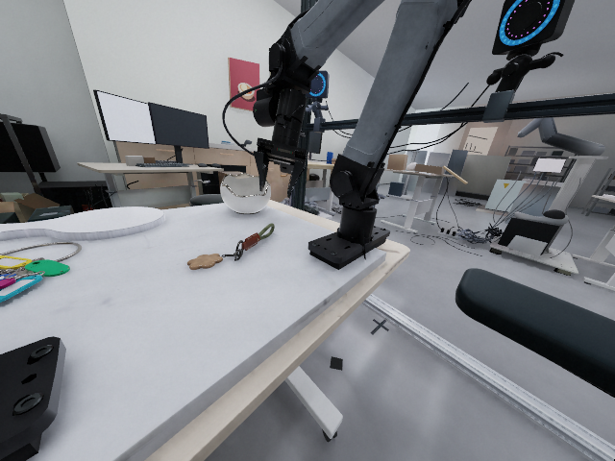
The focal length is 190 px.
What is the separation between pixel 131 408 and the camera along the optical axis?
0.400 feet

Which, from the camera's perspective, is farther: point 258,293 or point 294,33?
point 294,33

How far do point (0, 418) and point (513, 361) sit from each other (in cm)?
143.0

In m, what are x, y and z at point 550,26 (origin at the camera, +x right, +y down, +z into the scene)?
(0.629, -0.529, 0.485)

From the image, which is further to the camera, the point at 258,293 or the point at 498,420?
the point at 498,420

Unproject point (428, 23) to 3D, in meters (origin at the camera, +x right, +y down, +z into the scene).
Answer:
(0.136, -0.234, 0.212)

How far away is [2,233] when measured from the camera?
0.961 ft

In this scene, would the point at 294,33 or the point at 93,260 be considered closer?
the point at 93,260

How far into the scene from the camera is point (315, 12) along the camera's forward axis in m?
0.295

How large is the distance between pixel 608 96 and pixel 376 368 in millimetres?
1064

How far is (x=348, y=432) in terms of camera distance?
589 millimetres

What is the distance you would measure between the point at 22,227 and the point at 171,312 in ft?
1.194

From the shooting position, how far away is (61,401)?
4.81 inches

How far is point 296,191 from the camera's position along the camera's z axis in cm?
142.9

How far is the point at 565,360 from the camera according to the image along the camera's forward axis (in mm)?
141

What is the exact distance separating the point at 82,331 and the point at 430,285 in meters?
1.649

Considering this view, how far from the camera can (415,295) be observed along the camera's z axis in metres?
1.243
